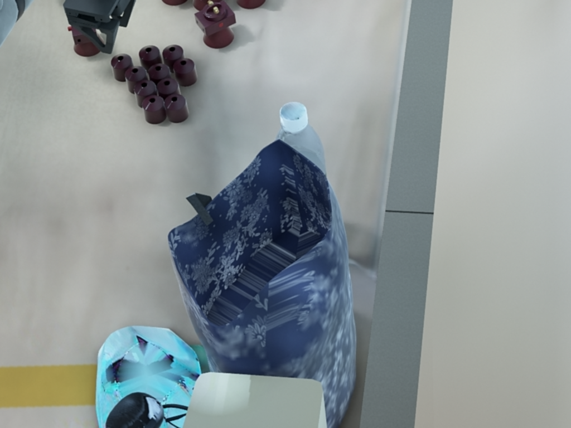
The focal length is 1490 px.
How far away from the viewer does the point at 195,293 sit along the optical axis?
1.611 m

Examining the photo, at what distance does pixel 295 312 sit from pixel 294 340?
0.028 m

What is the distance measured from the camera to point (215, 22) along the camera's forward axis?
2.050 meters

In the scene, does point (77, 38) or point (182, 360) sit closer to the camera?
point (182, 360)

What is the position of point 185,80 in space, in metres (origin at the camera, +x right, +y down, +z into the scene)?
(-0.136, -0.182, 2.035)

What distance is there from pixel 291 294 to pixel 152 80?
24.29 inches

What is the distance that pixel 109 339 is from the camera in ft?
5.759

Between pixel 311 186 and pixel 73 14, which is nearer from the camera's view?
pixel 311 186

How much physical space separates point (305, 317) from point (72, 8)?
0.623m

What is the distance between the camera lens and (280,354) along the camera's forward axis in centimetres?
149.6

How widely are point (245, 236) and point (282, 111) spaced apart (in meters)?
0.155

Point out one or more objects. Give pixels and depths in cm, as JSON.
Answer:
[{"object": "dark red cap", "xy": [172, 105], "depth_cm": 198.7}, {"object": "dark blue patterned bag", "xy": [245, 269], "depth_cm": 167.5}]

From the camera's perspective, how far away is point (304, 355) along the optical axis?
151.2 cm

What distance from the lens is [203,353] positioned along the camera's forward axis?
1.769 meters

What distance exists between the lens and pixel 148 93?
200.6 centimetres

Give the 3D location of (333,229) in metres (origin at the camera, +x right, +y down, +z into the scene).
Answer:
(0.049, 0.016, 1.533)

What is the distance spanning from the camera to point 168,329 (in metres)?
1.795

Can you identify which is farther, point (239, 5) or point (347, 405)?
point (239, 5)
